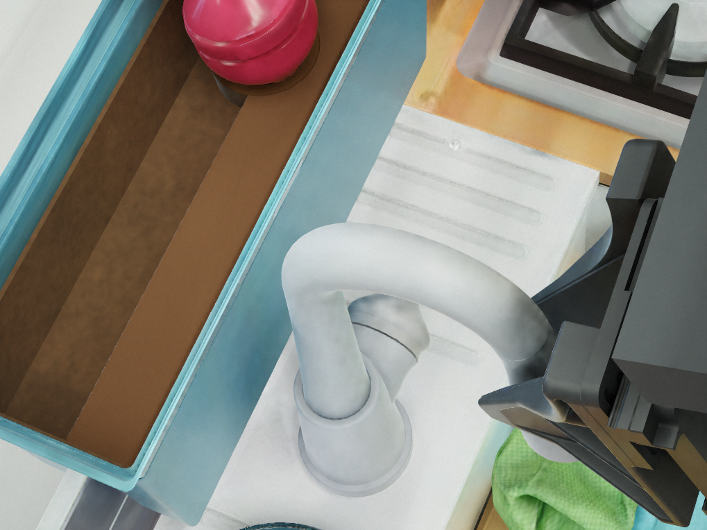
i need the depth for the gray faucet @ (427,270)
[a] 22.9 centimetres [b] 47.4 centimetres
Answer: b
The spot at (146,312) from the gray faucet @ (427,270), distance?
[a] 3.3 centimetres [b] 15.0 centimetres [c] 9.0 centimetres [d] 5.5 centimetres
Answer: b
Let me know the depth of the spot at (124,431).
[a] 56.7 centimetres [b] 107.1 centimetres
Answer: a
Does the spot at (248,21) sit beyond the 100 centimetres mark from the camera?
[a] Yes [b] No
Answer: b
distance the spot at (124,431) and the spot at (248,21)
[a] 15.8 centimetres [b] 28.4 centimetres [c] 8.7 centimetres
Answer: a
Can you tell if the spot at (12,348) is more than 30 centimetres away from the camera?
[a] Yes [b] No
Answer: a
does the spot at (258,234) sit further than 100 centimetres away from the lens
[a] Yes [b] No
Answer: b
